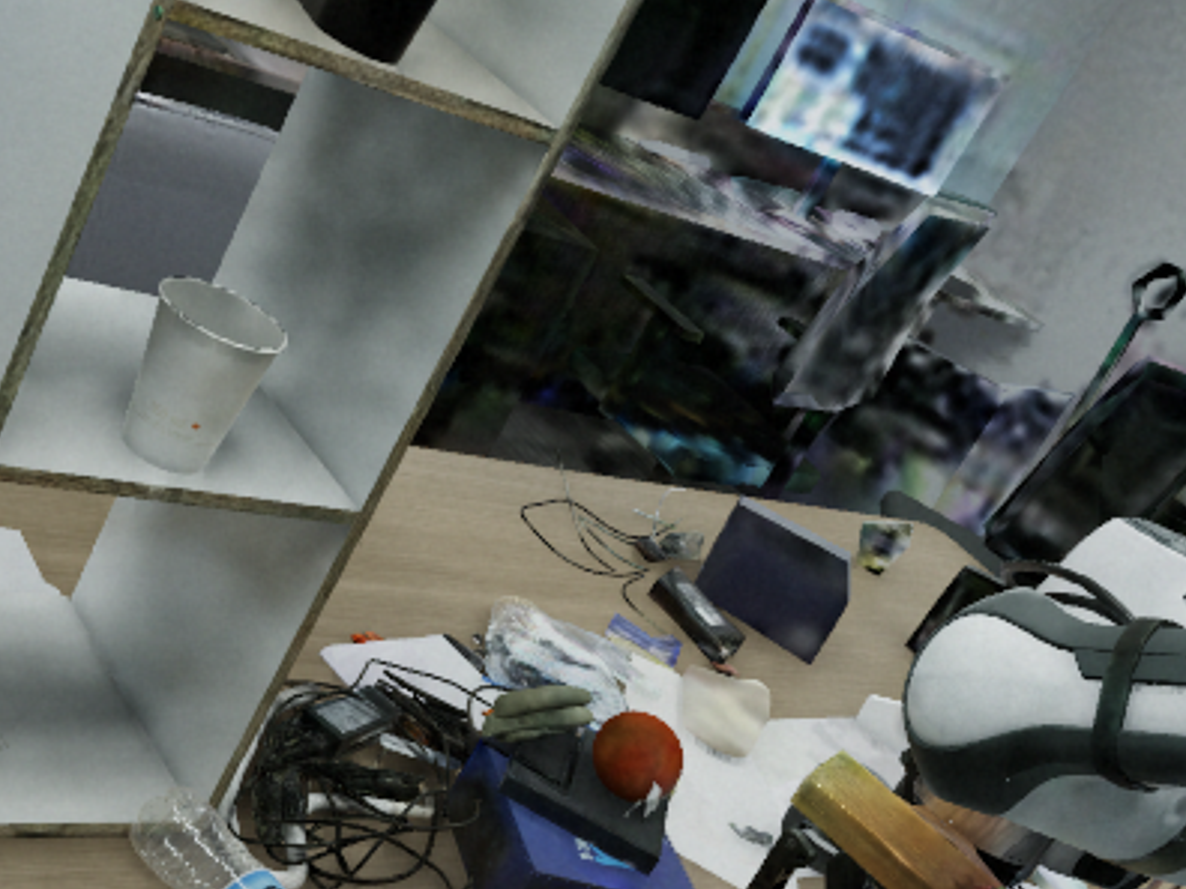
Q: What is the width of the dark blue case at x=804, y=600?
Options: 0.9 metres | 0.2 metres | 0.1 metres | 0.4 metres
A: 0.2 metres
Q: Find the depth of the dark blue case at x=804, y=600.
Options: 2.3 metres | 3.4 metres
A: 2.3 metres
